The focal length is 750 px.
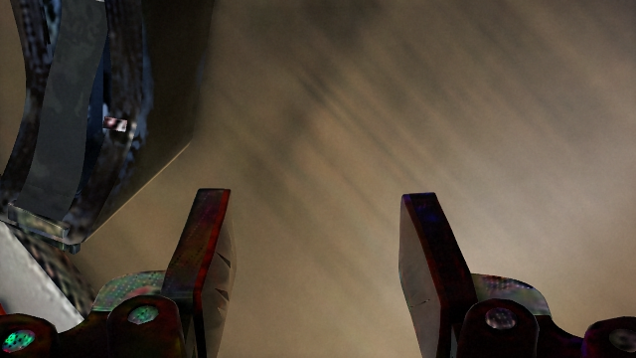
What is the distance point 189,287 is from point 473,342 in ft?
0.159

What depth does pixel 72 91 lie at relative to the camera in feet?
0.828

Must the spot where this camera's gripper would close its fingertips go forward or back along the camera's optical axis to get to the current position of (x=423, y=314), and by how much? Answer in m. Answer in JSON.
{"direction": "back", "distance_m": 0.023}

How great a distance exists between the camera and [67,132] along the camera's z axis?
255 mm

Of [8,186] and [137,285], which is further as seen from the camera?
[8,186]

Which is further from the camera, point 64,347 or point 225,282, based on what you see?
point 225,282

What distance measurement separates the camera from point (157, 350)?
0.367ft

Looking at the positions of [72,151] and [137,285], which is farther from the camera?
[72,151]

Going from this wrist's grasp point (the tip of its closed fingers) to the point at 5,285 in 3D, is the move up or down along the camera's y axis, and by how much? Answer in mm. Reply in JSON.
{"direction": "down", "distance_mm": 41}

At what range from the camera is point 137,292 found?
0.131 metres

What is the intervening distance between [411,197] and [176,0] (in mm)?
129

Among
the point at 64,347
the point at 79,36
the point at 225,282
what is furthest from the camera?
the point at 79,36

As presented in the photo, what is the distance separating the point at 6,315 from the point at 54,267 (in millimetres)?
237

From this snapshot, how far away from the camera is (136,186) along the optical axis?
267mm

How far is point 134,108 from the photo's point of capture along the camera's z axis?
0.249 metres

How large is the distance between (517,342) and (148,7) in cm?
16.3

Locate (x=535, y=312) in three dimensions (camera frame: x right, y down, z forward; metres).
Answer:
(0.037, 0.023, 0.128)

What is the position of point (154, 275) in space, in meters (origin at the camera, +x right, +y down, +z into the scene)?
(-0.030, 0.018, 0.135)

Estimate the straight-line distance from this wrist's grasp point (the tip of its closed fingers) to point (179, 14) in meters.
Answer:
0.118

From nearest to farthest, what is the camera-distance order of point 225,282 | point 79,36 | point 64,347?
1. point 64,347
2. point 225,282
3. point 79,36

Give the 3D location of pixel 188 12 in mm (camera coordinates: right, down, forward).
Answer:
(-45, -57, 256)

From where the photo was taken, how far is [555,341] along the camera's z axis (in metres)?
0.121

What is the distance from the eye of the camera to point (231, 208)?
0.157 meters

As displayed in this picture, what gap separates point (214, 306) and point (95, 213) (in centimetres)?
12.7

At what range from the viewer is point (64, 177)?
0.254m

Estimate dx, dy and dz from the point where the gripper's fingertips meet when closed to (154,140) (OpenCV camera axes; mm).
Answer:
(-59, -23, 102)
